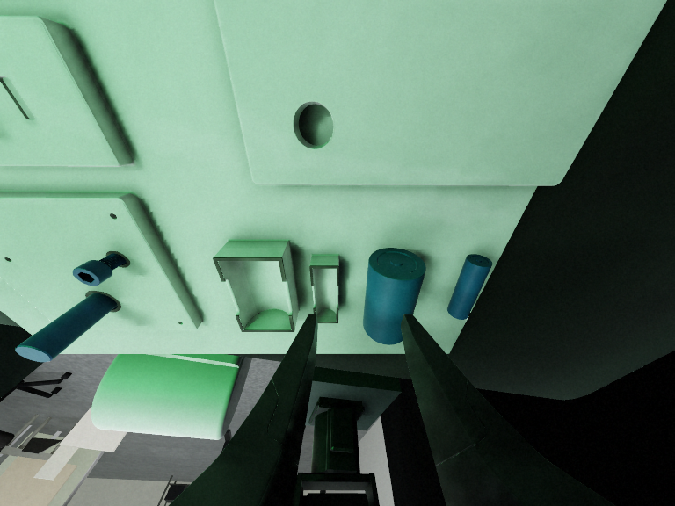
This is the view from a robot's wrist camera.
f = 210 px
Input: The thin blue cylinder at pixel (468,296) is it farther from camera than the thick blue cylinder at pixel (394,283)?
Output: Yep.
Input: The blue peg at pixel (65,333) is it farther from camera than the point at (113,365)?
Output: Nope.
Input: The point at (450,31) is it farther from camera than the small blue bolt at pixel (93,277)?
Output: Nope.
